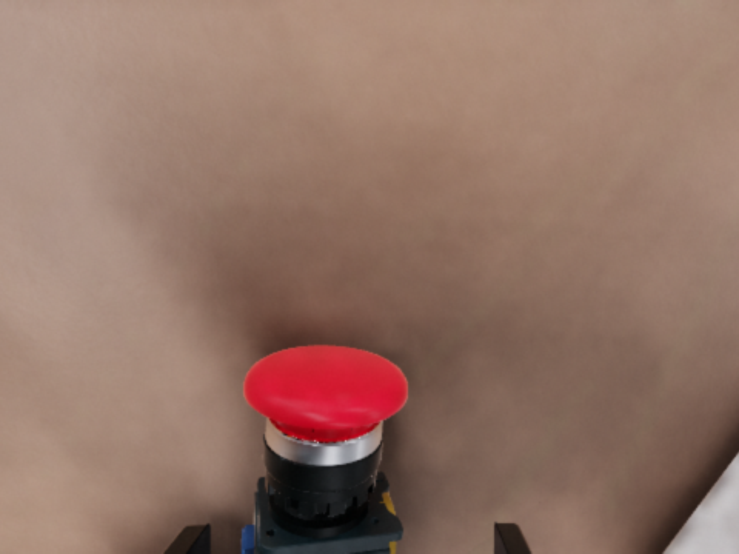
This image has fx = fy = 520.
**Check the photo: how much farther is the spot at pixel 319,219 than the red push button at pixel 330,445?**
1.0 inches

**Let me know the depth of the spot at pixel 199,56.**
5.2 inches

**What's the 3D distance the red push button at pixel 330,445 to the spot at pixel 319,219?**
2.4 inches

